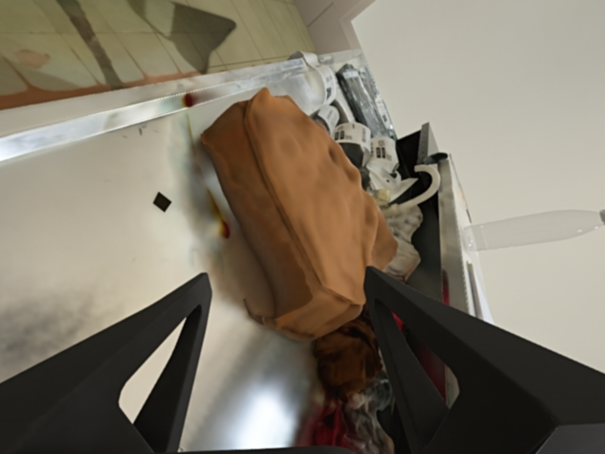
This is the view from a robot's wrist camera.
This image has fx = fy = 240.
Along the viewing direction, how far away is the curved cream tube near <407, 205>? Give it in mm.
about 676 mm
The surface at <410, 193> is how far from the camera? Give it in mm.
about 1333 mm
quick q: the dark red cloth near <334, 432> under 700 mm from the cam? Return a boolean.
true
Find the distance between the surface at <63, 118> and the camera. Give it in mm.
about 205 mm
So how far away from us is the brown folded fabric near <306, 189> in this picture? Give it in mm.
about 314 mm
